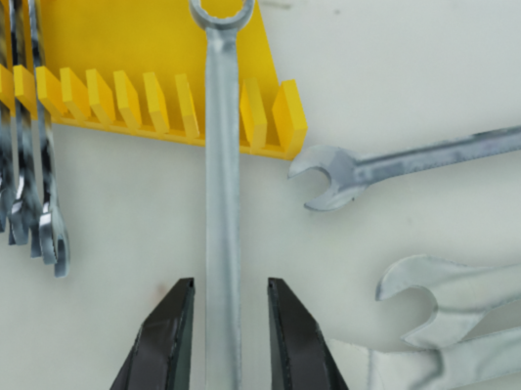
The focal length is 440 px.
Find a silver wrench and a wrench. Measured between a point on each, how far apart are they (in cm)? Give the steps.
Silver wrench: pixel (226, 56), depth: about 11.6 cm
Wrench: pixel (452, 295), depth: about 12.2 cm
Difference across the image: about 9.1 cm
Depth difference = 12.2 - 11.6 = 0.6 cm
Total distance = sqrt(difference across the image^2 + depth difference^2) = sqrt(9.1^2 + 0.6^2) = 9.1 cm
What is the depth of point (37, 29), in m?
0.14
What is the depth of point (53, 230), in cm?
11.7
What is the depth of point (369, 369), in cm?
11.8
